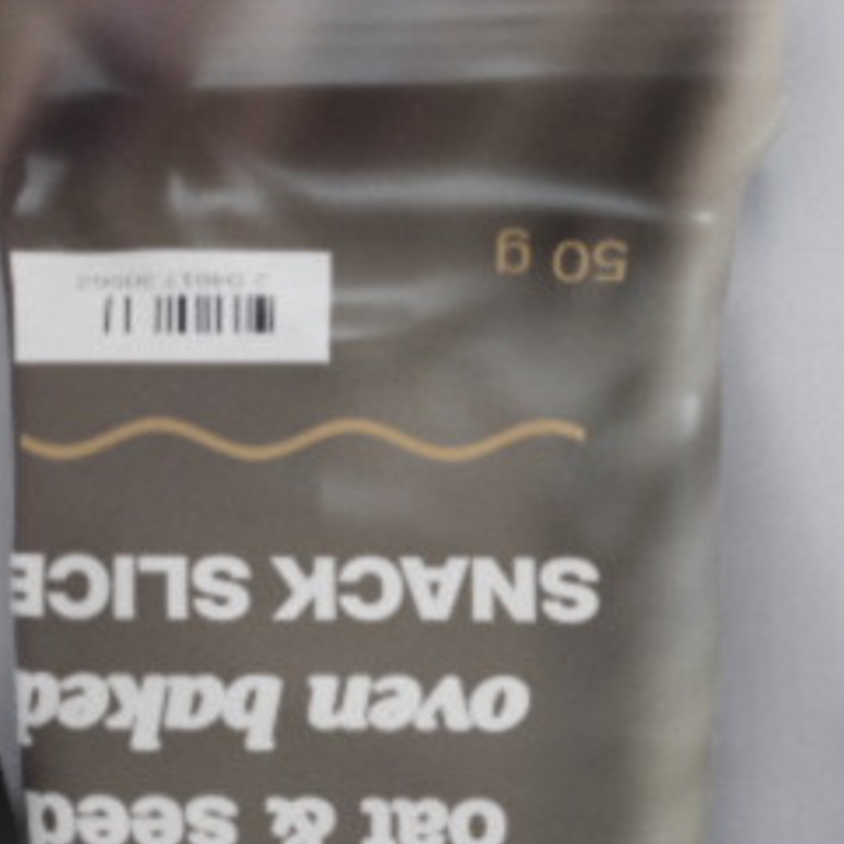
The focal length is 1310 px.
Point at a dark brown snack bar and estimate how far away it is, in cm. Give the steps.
Location: (400, 372)
Opposite edges: (18, 691), (717, 691)
Apparent span = 717 - 18 = 699 px
Actual span ≈ 5.5 cm
Depth = focal length * actual span / apparent span = 1310 * 5.5 / 699 = 10.3 cm
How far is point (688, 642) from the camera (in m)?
0.103
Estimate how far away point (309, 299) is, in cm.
9.9
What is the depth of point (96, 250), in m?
0.100
